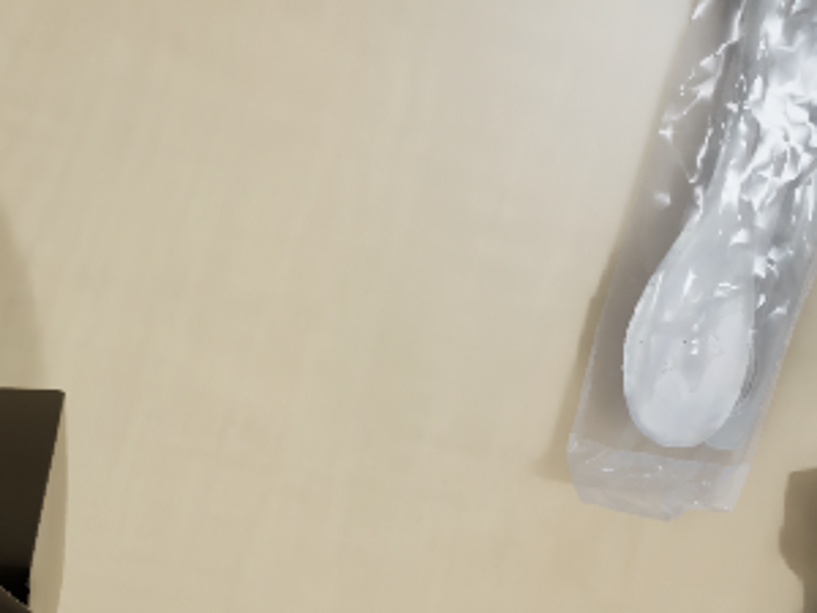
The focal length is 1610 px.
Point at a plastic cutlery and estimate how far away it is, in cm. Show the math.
Location: (728, 320)
Edge pixels: (631, 216), (816, 274)
Apparent size = √((816 - 631)² + (274 - 216)²) = 194 px
Physical size ≈ 4.7 cm
Distance = focal length · physical size / apparent size = 1610 · 4.7 / 194 = 39.0 cm
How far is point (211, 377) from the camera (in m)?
0.400
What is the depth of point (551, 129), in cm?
38.6
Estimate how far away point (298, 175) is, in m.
0.385
